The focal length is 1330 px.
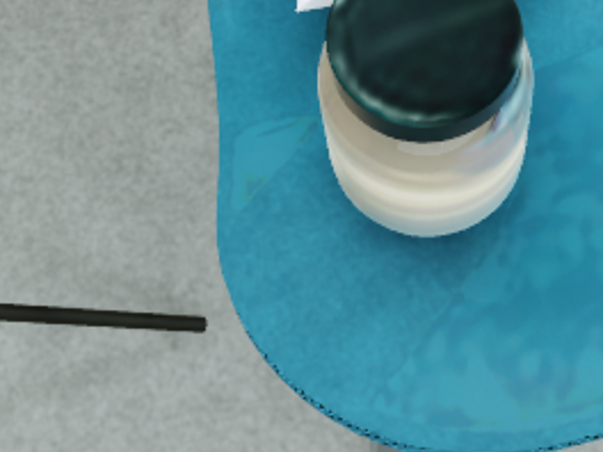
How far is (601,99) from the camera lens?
0.51m

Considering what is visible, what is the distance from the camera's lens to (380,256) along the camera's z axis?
1.636ft

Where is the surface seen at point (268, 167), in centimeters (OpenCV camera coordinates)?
(-1.3, -2.2, 51.1)

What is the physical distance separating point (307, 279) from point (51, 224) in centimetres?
83.5

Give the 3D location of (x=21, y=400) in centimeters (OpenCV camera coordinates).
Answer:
(-26.1, 16.3, 124.4)

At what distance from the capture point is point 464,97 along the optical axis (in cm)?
41.0

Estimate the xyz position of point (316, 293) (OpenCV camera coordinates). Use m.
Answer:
(0.005, 0.025, 0.496)

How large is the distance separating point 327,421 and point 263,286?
0.74 metres

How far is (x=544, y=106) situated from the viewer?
513mm

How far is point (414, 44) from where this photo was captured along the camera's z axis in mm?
416

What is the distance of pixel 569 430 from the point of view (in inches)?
18.79

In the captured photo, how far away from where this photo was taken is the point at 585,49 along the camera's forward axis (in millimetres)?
520

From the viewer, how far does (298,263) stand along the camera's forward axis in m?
0.50

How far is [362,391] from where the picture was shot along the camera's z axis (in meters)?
0.48
